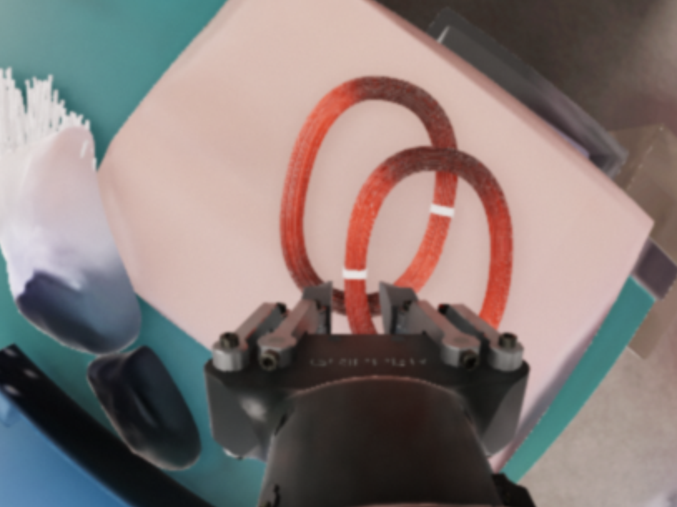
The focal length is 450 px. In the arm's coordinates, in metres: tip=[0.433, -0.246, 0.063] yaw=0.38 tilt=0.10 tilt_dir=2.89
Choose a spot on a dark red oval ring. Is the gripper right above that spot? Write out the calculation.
Dark red oval ring: at (499, 293)
Spot straight below the gripper: (357, 272)
Offset right in the picture: about 0.088 m
Offset up in the picture: about -0.014 m
Picture right, in the arm's axes = (cos(yaw), sin(yaw)) = (cos(0.38), sin(0.38)) = (0.929, 0.371)
Picture up, in the arm's axes = (-sin(yaw), cos(yaw)) = (-0.371, 0.929)
Move = offset right * picture right + offset up * picture up = 0.088 * (0.929, 0.371) + (-0.014) * (-0.371, 0.929) = (0.087, 0.020) m
Target = tip + move = (0.433, -0.246) + (0.087, 0.020) = (0.520, -0.226) m
Distance to move = sqrt(0.087^2 + 0.020^2) = 0.089 m
Lined up (within 0.02 m)? 0.089 >= 0.02, so no
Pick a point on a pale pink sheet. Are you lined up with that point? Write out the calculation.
Pale pink sheet: at (271, 67)
Spot straight below the gripper: (357, 272)
Offset right in the picture: about -0.057 m
Offset up in the picture: about 0.125 m
Picture right, in the arm's axes = (cos(yaw), sin(yaw)) = (cos(0.38), sin(0.38)) = (0.929, 0.371)
Picture up, in the arm's axes = (-sin(yaw), cos(yaw)) = (-0.371, 0.929)
Move = offset right * picture right + offset up * picture up = -0.057 * (0.929, 0.371) + 0.125 * (-0.371, 0.929) = (-0.099, 0.095) m
Target = tip + move = (0.433, -0.246) + (-0.099, 0.095) = (0.334, -0.151) m
Distance to move = sqrt((-0.099)^2 + 0.095^2) = 0.137 m
Lined up (within 0.02 m)? 0.137 >= 0.02, so no
